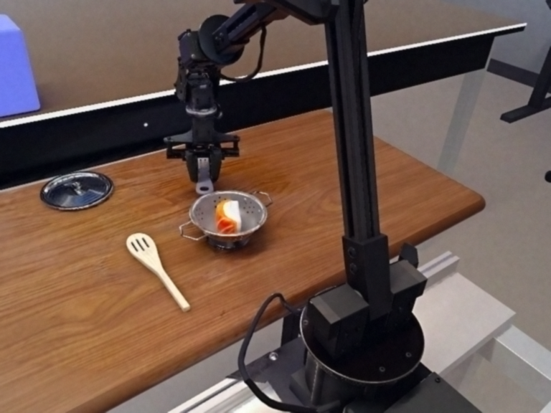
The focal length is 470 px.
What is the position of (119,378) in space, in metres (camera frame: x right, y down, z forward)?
(-0.144, 0.159, 0.432)

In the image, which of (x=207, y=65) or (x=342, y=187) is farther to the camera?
(x=207, y=65)

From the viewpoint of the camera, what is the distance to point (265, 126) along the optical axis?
0.886 m

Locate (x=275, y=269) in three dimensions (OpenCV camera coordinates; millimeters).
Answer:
(0, 76, 565)

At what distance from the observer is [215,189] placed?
0.699 metres

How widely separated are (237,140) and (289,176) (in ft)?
0.453

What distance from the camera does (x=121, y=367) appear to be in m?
0.441

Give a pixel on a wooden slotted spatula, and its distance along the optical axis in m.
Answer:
[152, 257], 0.559 m

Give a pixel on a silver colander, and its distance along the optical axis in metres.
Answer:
[245, 217], 0.620 metres

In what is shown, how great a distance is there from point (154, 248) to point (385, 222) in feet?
1.036

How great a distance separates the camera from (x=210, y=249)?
1.925 ft

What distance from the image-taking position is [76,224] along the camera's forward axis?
2.004 ft

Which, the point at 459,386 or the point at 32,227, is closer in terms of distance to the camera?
the point at 32,227

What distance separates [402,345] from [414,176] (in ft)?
1.419

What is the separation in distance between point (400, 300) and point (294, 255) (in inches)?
8.82

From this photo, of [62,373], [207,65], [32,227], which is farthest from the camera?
[32,227]

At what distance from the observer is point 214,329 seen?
1.591 feet

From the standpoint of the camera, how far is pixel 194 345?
1.530 ft

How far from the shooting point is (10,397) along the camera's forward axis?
1.345 feet

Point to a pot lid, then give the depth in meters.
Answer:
(77, 186), 0.662 meters
